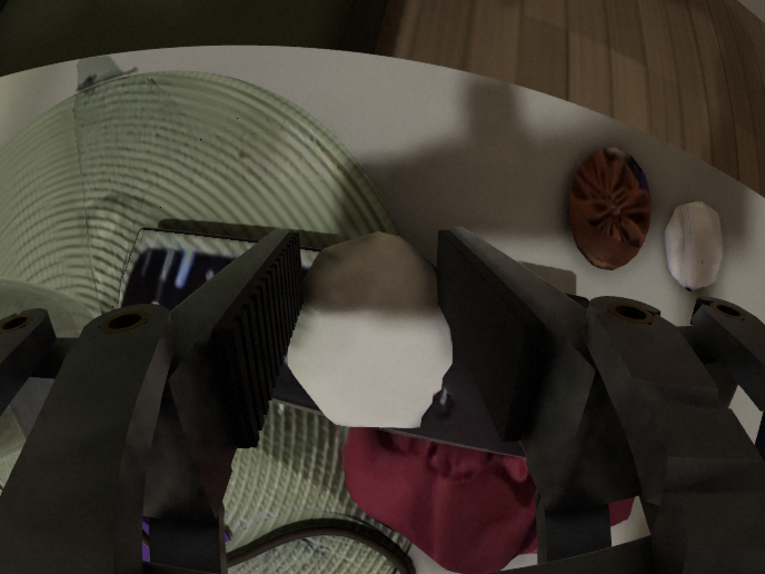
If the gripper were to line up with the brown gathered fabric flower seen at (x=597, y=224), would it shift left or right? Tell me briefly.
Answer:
Right, I think.
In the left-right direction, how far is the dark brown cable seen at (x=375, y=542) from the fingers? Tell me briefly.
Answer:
0.5 cm to the right, approximately.
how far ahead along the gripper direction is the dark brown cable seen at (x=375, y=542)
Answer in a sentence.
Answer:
The dark brown cable seen at (x=375, y=542) is 1.3 cm ahead.
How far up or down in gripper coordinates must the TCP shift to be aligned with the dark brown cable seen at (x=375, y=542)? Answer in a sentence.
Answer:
The TCP, moving up or down in the end effector's frame to center on the dark brown cable seen at (x=375, y=542), needs to go 14.5 cm down.
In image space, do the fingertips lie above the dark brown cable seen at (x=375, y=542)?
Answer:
Yes.
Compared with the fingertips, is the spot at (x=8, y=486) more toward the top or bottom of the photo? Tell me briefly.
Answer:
The spot at (x=8, y=486) is nearer the bottom of the photo than the fingertips.
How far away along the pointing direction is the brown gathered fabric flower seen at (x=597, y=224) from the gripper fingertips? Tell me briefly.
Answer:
Approximately 7.0 cm.
